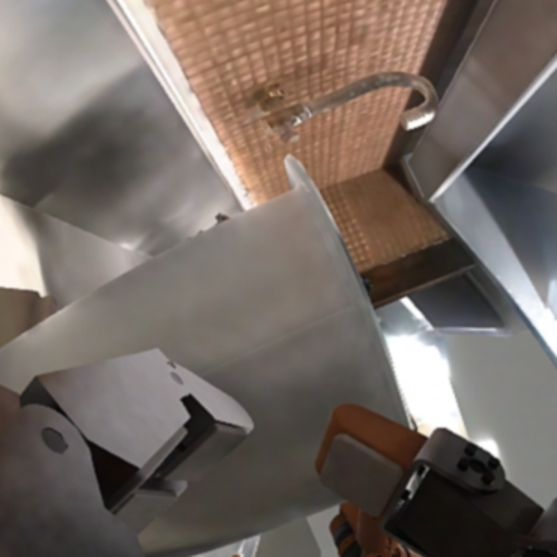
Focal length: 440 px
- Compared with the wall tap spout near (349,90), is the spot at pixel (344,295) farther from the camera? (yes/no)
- No.
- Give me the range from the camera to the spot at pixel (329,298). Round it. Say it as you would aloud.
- Six inches.
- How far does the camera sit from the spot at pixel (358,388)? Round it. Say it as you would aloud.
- Six inches.
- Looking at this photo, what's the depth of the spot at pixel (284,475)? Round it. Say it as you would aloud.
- Six inches.
